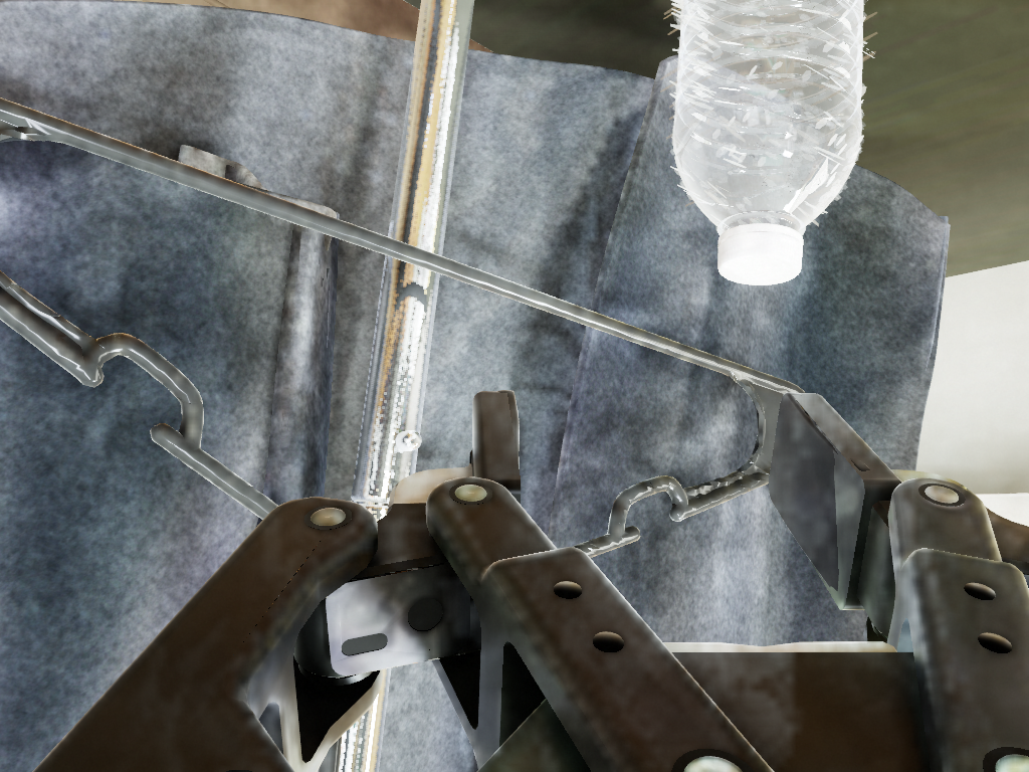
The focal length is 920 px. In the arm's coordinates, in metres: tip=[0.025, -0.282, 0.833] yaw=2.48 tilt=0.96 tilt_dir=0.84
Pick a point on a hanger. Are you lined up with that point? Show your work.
Hanger: pixel (769, 403)
Spot straight below the gripper: above the image
Gap right in the image: about 0.108 m
Gap up in the image: about -0.262 m
Image right, in the arm's axes = (cos(yaw), sin(yaw)) = (cos(2.48), sin(2.48)) = (-0.789, 0.614)
Image up, in the arm's axes = (-sin(yaw), cos(yaw)) = (-0.614, -0.789)
Move = gap right * image right + gap up * image up = 0.108 * (-0.789, 0.614) + (-0.262) * (-0.614, -0.789) = (0.076, 0.273) m
Goal = tip + move = (0.025, -0.282) + (0.076, 0.273) = (0.101, -0.009) m
Distance to move = sqrt(0.076^2 + 0.273^2) = 0.283 m
Lined up (within 0.02 m)? 0.283 >= 0.02, so no
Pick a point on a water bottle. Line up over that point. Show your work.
Water bottle: pixel (744, 130)
Spot straight below the gripper: above the image
Gap right in the image: about 0.044 m
Gap up in the image: about -0.101 m
Image right, in the arm's axes = (cos(yaw), sin(yaw)) = (cos(2.48), sin(2.48)) = (-0.789, 0.614)
Image up, in the arm's axes = (-sin(yaw), cos(yaw)) = (-0.614, -0.789)
Move = gap right * image right + gap up * image up = 0.044 * (-0.789, 0.614) + (-0.101) * (-0.614, -0.789) = (0.027, 0.107) m
Goal = tip + move = (0.025, -0.282) + (0.027, 0.107) = (0.052, -0.175) m
Distance to move = sqrt(0.027^2 + 0.107^2) = 0.110 m
Already lined up (within 0.02 m)? 0.110 >= 0.02, so no
